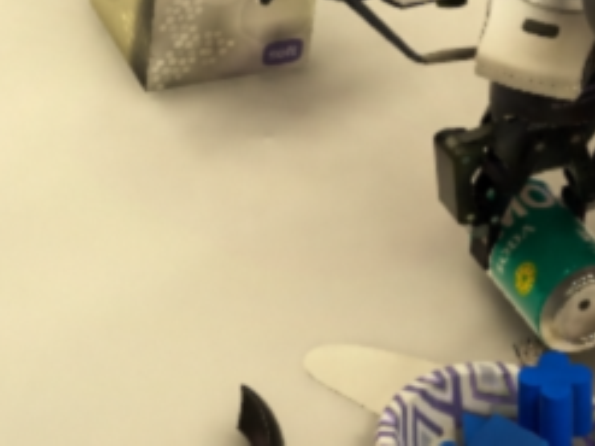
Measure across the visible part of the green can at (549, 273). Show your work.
Real size ~ 6.5 cm
Edges: (513, 305), (593, 236)
Size in the image = sqrt((593 - 513)**2 + (305 - 236)**2) = 106 px
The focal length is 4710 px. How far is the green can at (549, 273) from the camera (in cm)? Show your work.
Depth = focal length * real size / size in the image = 4710 * 6.5 / 106 = 288.8 cm
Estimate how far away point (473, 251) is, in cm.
291.2
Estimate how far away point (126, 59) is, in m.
3.09
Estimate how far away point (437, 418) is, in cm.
279.6
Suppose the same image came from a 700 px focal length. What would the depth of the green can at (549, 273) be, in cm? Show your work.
Depth = focal length * real size / size in the image = 700 * 6.5 / 106 = 42.9 cm
